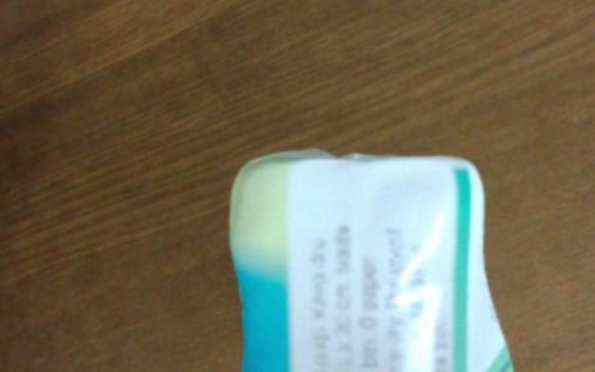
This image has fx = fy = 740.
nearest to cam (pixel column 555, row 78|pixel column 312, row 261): pixel column 312, row 261
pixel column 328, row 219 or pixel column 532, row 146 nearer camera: pixel column 328, row 219
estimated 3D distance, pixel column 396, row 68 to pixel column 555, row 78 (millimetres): 77
